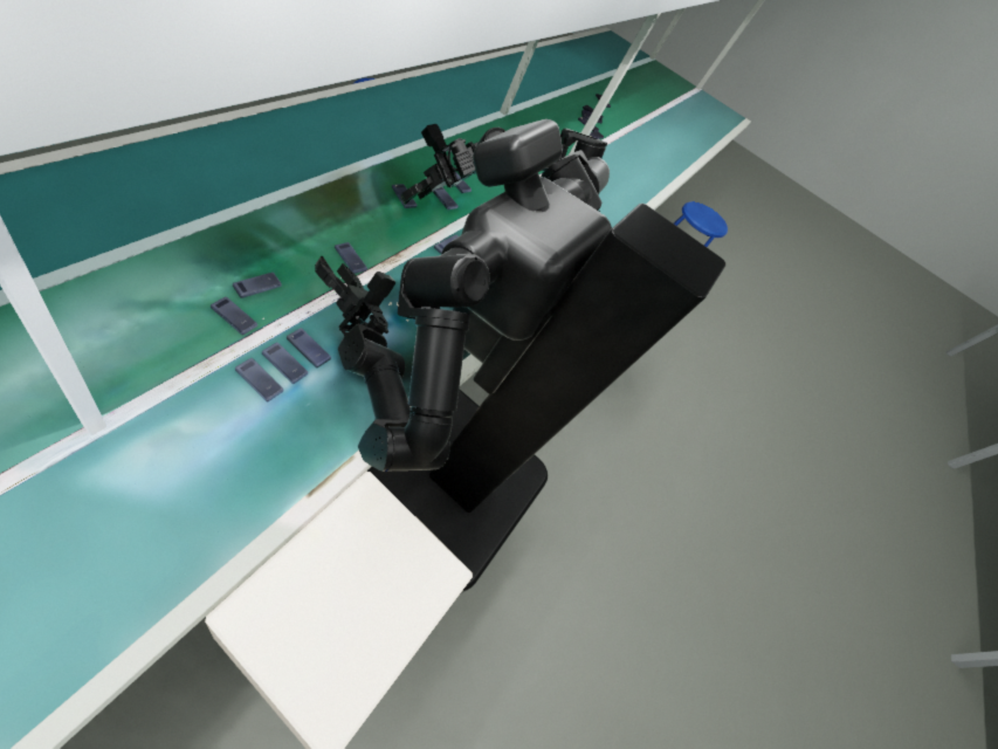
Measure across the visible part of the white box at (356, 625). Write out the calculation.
True size ~ 31.8 cm
Edges: (284, 545), (399, 673)
Size in pixels = sqrt((399 - 284)**2 + (673 - 545)**2) = 172 px
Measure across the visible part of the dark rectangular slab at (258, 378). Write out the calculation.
True size ~ 11.4 cm
Edges: (242, 362), (276, 396)
Size in pixels = sqrt((276 - 242)**2 + (396 - 362)**2) = 48 px
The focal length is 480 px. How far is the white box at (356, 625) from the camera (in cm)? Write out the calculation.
Depth = focal length * true size / size in pixels = 480 * 31.8 / 172 = 88.7 cm
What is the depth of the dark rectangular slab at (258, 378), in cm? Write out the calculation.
Depth = focal length * true size / size in pixels = 480 * 11.4 / 48 = 114.0 cm
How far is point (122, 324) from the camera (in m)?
1.083
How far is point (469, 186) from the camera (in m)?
1.806
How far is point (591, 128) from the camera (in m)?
2.006
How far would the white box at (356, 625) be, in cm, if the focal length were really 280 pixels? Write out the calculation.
Depth = focal length * true size / size in pixels = 280 * 31.8 / 172 = 51.8 cm
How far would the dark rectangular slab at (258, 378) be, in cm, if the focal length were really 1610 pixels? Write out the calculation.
Depth = focal length * true size / size in pixels = 1610 * 11.4 / 48 = 382.4 cm
